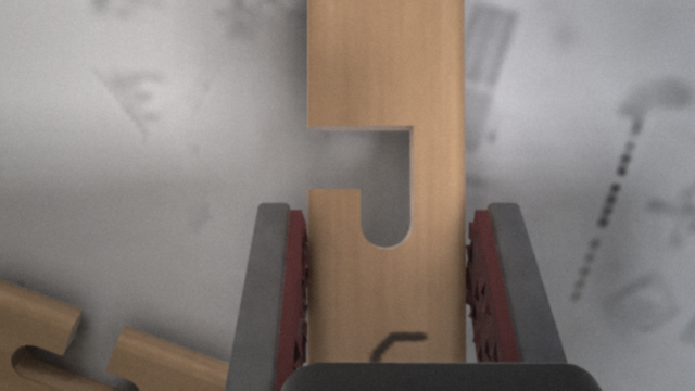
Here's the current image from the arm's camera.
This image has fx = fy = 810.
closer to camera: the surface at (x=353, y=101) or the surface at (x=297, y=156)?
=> the surface at (x=353, y=101)
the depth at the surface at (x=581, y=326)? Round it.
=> approx. 8 inches
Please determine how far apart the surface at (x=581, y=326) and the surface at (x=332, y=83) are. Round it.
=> approx. 4 inches
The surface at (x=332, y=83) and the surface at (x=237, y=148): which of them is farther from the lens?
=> the surface at (x=237, y=148)
